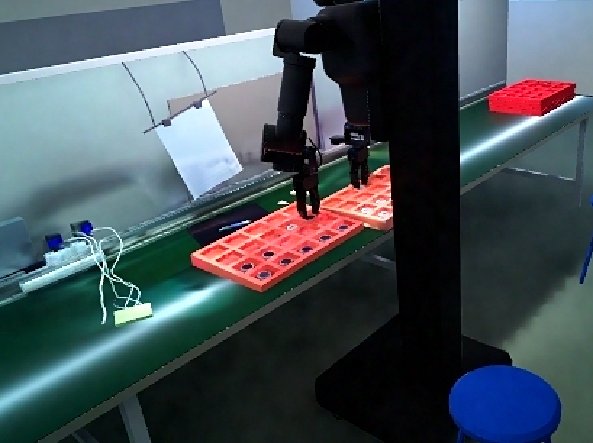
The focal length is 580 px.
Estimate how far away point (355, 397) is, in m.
2.083
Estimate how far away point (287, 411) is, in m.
2.347
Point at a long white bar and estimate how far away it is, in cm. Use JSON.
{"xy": [70, 269], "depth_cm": 190.0}
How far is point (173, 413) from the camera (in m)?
2.383
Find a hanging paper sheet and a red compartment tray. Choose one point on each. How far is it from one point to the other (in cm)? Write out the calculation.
Hanging paper sheet: at (186, 132), depth ≈ 204.8 cm
Red compartment tray: at (219, 261), depth ≈ 191.0 cm
Offset in the image plane ≈ 47.3 cm
Depth offset = 204.8 - 191.0 = 13.8 cm
Total distance = sqrt(offset in the image plane^2 + depth offset^2) = sqrt(47.3^2 + 13.8^2) = 49.3 cm
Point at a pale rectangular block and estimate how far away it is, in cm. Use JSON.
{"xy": [129, 317], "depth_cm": 166.1}
